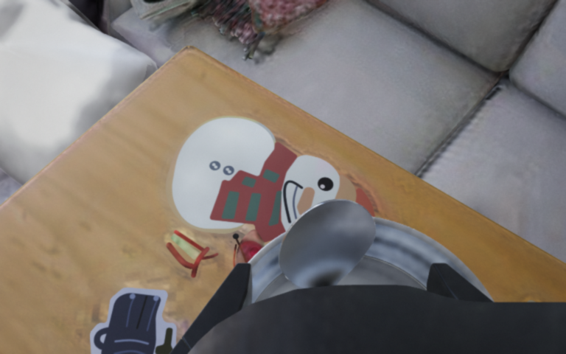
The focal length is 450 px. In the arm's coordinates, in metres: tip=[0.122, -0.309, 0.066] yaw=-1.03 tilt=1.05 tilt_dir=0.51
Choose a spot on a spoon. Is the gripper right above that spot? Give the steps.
Spoon: pixel (319, 242)
Going straight down, the gripper lands at: (299, 353)
Error right in the picture ≈ -0.002 m
Error up in the picture ≈ 0.021 m
Picture right, in the arm's axes = (cos(yaw), sin(yaw)) = (cos(-1.03), sin(-1.03)) = (0.515, -0.857)
Picture up, in the arm's axes = (-sin(yaw), cos(yaw)) = (0.857, 0.515)
Move = error right × picture right + error up × picture up = -0.002 × (0.515, -0.857) + 0.021 × (0.857, 0.515) = (0.017, 0.013) m
Target = tip + move = (0.122, -0.309) + (0.017, 0.013) = (0.139, -0.296) m
Distance to move = √(0.017² + 0.013²) = 0.021 m
Lined up (within 0.02 m)? 0.021 ≥ 0.02, so no
